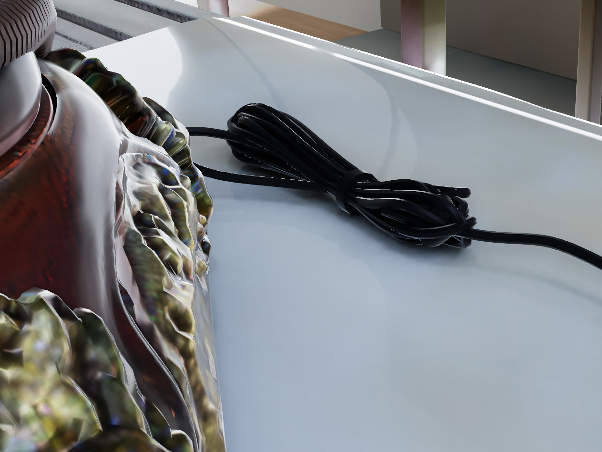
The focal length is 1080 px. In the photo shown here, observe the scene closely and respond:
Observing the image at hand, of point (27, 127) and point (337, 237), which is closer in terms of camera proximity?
point (27, 127)

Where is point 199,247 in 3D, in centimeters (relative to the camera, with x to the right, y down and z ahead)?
(-2.4, 0.5, 25.5)

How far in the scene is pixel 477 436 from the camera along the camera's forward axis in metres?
0.224

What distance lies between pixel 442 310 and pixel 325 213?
0.226 feet

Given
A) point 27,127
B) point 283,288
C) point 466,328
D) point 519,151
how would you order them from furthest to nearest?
point 519,151 > point 283,288 > point 466,328 > point 27,127

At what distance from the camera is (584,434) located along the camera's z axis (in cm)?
22.2

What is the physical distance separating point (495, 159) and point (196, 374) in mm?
190

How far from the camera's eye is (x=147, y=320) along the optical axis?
0.625 ft

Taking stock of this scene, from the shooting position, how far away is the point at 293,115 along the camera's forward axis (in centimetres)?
41.1

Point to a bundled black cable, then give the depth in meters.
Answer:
(434, 221), 0.291 meters

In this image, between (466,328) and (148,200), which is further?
(466,328)

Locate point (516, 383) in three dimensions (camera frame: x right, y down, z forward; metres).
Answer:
(0.048, 0.035, 0.241)

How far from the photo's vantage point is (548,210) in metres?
0.320

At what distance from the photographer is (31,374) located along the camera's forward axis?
154 millimetres

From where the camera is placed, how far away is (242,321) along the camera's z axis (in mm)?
273

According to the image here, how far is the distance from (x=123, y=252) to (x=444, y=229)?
0.112m

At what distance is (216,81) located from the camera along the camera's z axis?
0.456 metres

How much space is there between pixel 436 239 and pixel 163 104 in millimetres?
176
